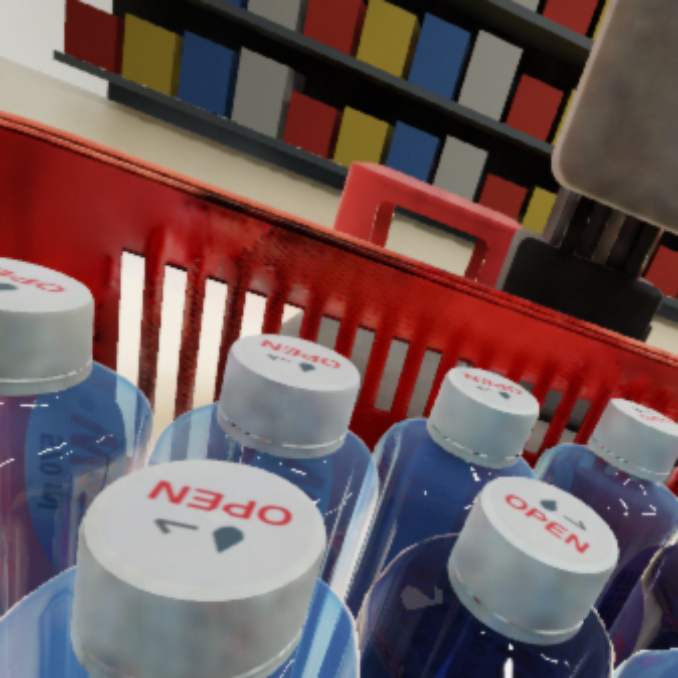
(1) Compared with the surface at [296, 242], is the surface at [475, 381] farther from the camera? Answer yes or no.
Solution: No
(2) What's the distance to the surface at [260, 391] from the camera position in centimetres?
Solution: 13.0 centimeters
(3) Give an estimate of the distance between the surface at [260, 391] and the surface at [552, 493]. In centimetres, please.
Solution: 7.0 centimeters
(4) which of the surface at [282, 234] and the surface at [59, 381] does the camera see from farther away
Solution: The surface at [282, 234]
